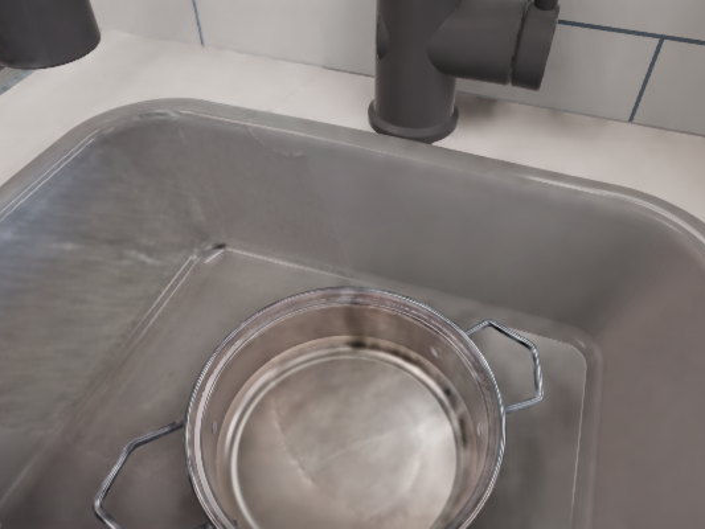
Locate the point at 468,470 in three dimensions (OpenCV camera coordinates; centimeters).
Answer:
(4.0, 7.0, 19.7)

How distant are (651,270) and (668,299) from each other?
1.2 centimetres

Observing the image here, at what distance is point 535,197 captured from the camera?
0.202 meters

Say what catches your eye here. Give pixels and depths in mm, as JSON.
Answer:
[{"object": "silver metal pot", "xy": [361, 377], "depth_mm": 225}, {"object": "tap lever", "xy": [537, 52], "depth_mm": 187}]

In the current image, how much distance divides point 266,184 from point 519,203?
10.4 cm

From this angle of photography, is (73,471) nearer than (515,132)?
Yes

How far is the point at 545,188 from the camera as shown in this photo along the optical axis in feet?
0.653

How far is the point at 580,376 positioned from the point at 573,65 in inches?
4.82

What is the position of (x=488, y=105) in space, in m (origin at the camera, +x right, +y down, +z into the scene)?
(0.058, -0.068, 0.245)

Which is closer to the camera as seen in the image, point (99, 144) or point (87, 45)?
point (87, 45)

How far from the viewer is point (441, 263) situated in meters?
0.239

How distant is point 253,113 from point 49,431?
0.139 meters

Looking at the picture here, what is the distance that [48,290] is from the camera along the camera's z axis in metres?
0.208

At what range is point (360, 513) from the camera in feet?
0.622

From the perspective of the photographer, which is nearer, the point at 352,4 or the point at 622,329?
the point at 622,329

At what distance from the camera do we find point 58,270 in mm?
212

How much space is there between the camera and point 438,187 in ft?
0.702

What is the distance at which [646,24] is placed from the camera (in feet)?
0.679
